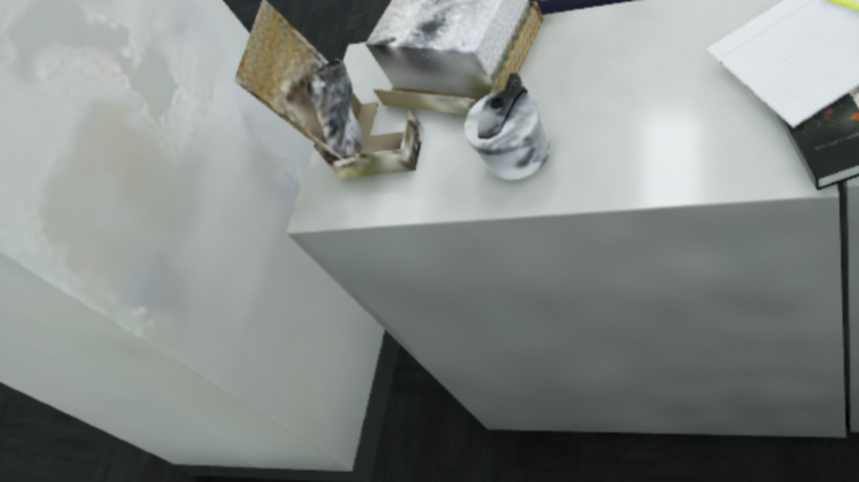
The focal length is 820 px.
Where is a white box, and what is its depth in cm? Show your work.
Pixel: (449, 11)
Endpoints: (378, 21), (516, 35)
Apparent span = √((516 − 378)² + (35 − 21)²) = 139 px
Physical span ≈ 25.9 cm
Depth = focal length × physical span ÷ apparent span = 820 × 25.9 ÷ 139 = 152.8 cm
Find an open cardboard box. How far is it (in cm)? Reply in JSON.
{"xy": [278, 73], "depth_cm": 137.3}
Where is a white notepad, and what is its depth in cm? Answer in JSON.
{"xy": [807, 71], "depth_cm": 124.4}
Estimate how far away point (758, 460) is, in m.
1.98
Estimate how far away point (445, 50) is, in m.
1.41
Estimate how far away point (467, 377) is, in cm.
193.4
